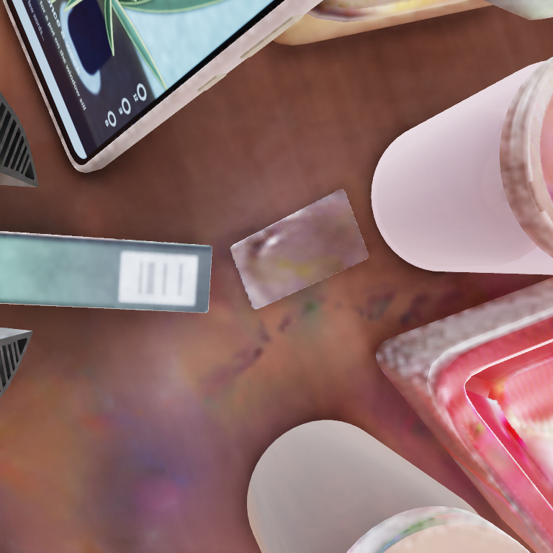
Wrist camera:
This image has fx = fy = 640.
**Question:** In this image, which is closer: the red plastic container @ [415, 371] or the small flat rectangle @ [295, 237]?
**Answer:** The red plastic container

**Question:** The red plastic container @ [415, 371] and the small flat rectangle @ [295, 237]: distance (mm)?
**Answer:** 87 millimetres

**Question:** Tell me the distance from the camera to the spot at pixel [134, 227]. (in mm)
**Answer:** 256 millimetres

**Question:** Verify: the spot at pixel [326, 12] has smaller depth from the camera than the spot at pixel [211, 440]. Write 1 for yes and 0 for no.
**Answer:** 1

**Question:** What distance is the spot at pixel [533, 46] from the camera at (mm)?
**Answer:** 294 millimetres

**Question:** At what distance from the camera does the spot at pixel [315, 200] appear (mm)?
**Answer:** 272 millimetres

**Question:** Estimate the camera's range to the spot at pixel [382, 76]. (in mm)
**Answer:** 278 millimetres

